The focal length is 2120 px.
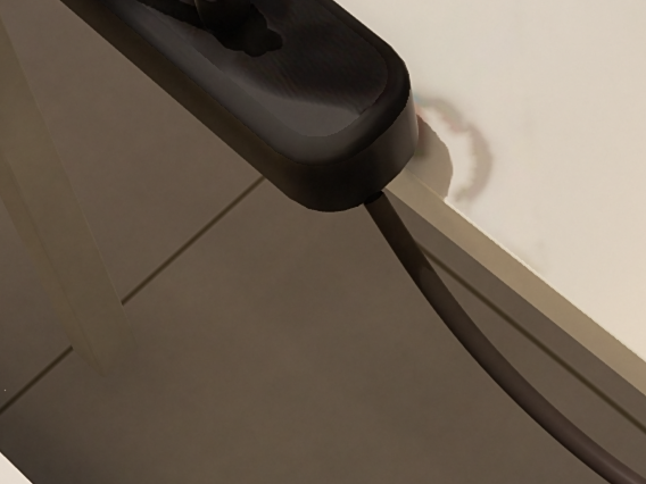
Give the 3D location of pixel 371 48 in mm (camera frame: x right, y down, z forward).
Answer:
(16, -65, 707)

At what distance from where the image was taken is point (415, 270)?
72.2 centimetres

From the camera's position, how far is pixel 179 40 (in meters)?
0.719

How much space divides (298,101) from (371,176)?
3.6cm

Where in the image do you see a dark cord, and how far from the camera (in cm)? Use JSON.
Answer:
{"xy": [430, 281], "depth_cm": 72.3}

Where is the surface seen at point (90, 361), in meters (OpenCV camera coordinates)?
(-0.186, 0.096, 1.698)

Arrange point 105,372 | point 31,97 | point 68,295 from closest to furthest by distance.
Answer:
point 31,97 < point 68,295 < point 105,372

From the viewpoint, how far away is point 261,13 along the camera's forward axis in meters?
0.720

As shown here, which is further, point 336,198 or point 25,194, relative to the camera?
point 25,194

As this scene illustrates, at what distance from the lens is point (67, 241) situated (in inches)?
60.55

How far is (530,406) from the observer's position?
2.372 ft

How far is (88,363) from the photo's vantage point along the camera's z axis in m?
1.709

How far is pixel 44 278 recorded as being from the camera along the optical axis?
5.246 ft

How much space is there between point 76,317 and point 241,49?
0.924 m

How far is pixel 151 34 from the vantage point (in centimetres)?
72.5

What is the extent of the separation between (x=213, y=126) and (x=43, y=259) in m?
0.830

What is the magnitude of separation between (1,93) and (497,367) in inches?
28.06

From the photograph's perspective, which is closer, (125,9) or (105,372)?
(125,9)
